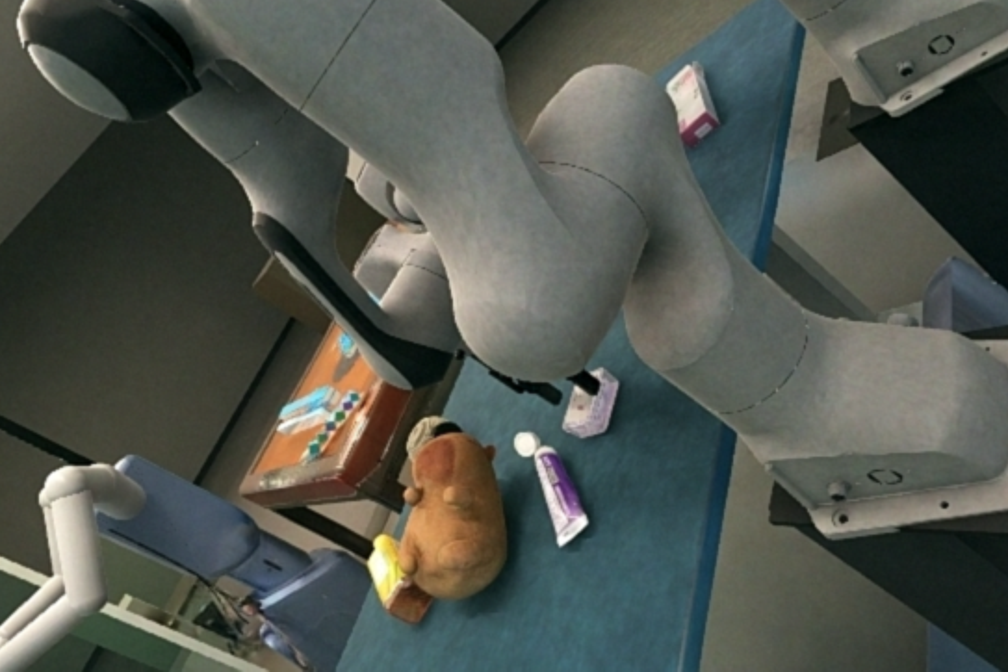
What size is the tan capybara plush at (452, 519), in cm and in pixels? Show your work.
Real span ≈ 21.1 cm
Opposite edges: (452, 432), (452, 599)
Span in pixels = 599 − 432 = 167 px
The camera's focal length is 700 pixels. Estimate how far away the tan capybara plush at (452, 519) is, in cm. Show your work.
Depth = focal length × real span / span in pixels = 700 × 21.1 / 167 = 88.4 cm
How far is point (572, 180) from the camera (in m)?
0.45
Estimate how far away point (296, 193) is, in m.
0.61
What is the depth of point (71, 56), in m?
0.42
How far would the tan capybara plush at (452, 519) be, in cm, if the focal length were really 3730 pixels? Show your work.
Depth = focal length × real span / span in pixels = 3730 × 21.1 / 167 = 471.3 cm
